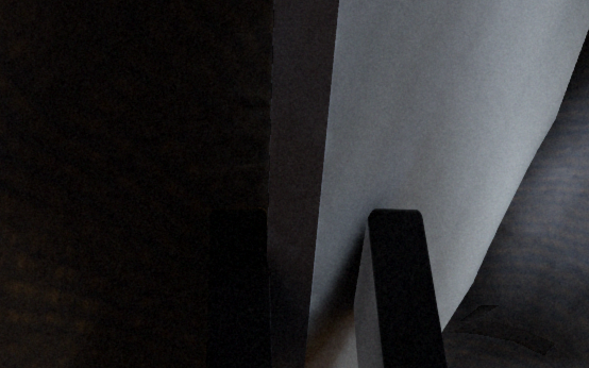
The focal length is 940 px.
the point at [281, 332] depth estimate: 12.1 cm
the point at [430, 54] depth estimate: 10.9 cm
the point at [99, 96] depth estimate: 10.8 cm
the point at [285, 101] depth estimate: 9.0 cm
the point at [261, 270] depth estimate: 11.1 cm
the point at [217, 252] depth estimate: 11.3 cm
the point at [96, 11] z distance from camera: 9.4 cm
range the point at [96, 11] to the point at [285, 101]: 2.2 cm
